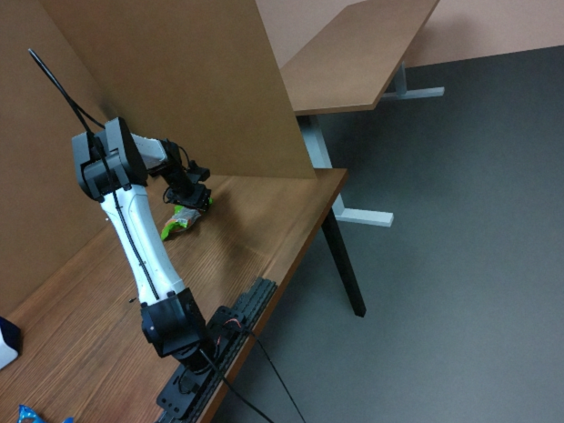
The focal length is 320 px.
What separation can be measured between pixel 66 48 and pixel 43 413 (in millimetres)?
1030

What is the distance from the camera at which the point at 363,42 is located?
5.604 feet

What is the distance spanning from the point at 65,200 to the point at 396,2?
217.6cm

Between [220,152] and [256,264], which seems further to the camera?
[220,152]

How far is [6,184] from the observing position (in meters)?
0.943

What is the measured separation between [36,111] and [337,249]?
40.86 inches

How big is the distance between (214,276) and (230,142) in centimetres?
43.2

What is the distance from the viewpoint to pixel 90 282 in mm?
956

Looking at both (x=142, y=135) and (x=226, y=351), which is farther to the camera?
(x=142, y=135)

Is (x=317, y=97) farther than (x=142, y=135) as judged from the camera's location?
Yes

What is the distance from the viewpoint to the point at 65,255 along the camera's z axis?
42.86 inches

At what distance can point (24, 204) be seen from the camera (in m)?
0.981

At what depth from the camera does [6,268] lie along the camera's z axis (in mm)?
962

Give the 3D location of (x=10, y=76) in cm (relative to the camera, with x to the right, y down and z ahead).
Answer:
(-77.7, -38.5, 92.8)

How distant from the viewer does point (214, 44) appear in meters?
0.779

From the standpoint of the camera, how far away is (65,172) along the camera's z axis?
1065 millimetres

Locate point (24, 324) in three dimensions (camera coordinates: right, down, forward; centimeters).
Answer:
(-73.4, 32.2, 91.9)

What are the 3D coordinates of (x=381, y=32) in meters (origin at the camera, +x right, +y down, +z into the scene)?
(0.532, -0.957, 1.725)

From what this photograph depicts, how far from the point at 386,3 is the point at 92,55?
6.243 feet

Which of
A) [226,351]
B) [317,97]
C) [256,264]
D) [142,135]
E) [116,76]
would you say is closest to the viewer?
[226,351]

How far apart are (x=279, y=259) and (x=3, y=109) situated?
89.9 centimetres

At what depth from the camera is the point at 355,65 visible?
1.511 meters

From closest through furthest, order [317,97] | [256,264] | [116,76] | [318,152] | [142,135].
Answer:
[256,264]
[116,76]
[142,135]
[317,97]
[318,152]
